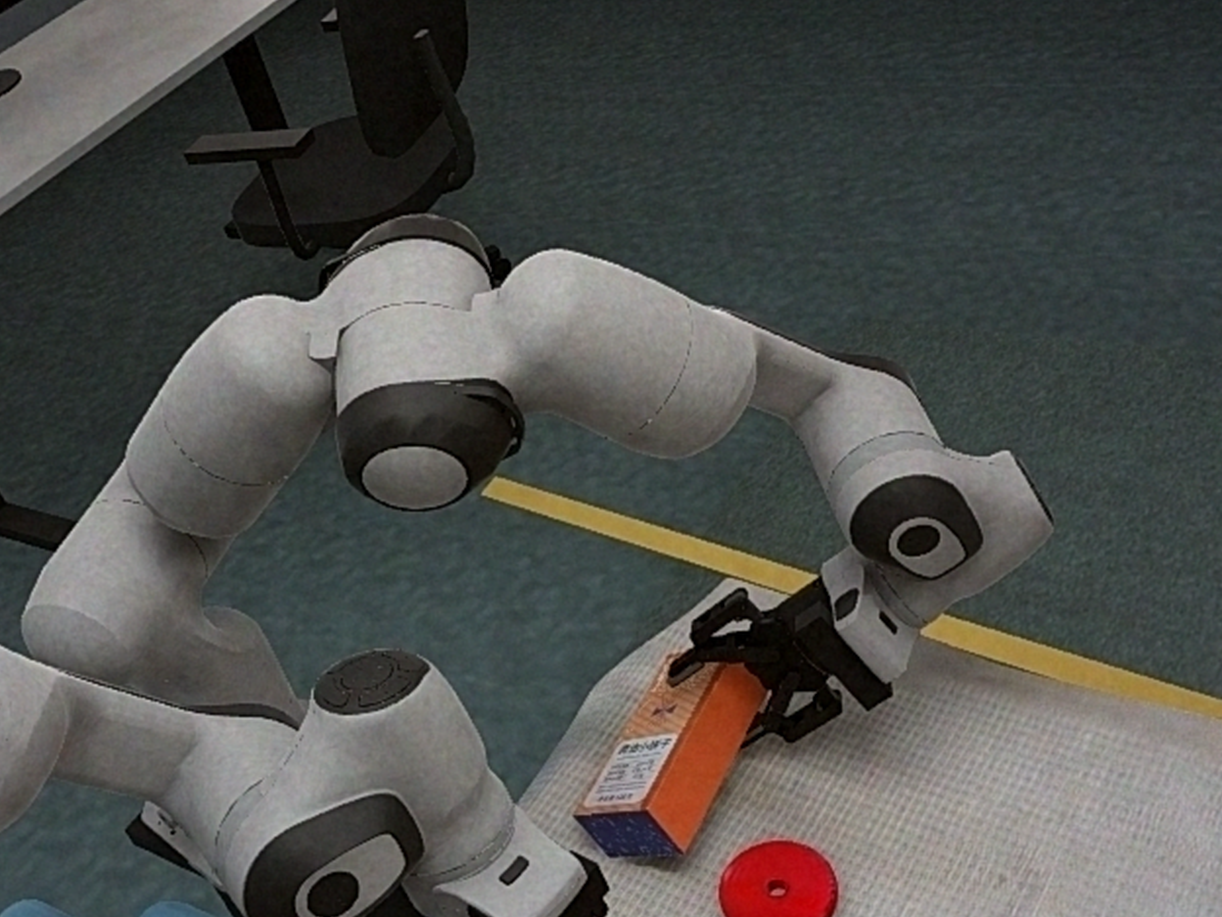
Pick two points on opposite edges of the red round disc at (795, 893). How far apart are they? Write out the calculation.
True size: about 9.4 cm
Opposite edges: (718, 893), (838, 893)
Size in pixels = 838 - 718 = 120 px
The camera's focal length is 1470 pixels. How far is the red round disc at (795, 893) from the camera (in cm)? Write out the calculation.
Distance = focal length * true size / size in pixels = 1470 * 9.4 / 120 = 115.2 cm
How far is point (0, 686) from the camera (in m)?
0.738
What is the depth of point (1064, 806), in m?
1.181
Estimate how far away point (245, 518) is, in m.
1.070
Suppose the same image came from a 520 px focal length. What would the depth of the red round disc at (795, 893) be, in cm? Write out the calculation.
Distance = focal length * true size / size in pixels = 520 * 9.4 / 120 = 40.7 cm
